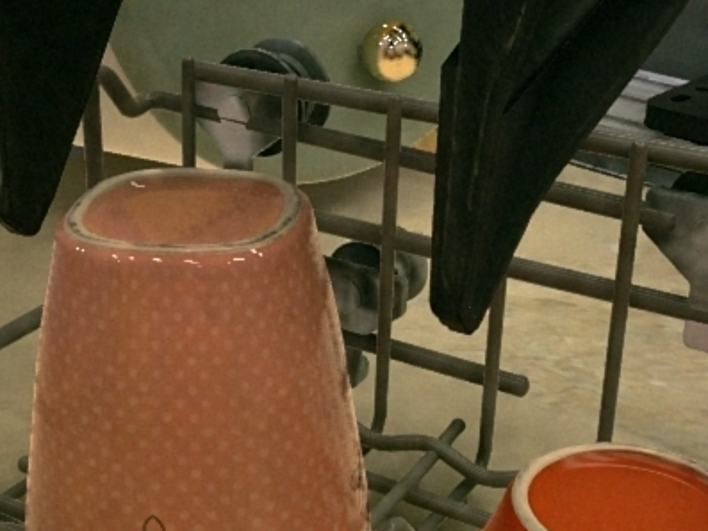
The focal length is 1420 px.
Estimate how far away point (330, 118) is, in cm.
48.8
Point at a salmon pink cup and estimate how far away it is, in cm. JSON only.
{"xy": [246, 437], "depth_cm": 24.3}
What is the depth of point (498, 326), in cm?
33.5
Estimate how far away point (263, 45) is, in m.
0.38
